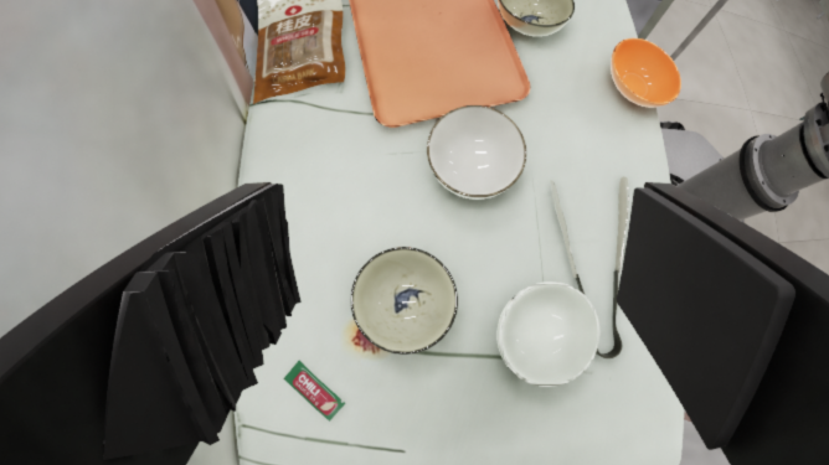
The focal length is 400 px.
What's the minimum gripper opening that fits around the beige grey bowl at (x=382, y=301)?
Answer: 11.4 cm
What's the minimum gripper opening that fits around the brown-rimmed white bowl at (x=487, y=150)?
Answer: 11.5 cm
For the beige grey bowl at (x=382, y=301) and the orange bowl at (x=629, y=67), which is farther from the camera?
Answer: the orange bowl
What's the z-distance of the orange tray from the camera?
Answer: 54.3 cm
Give me the depth of the brown-rimmed white bowl at (x=487, y=150).
Answer: 50.5 cm
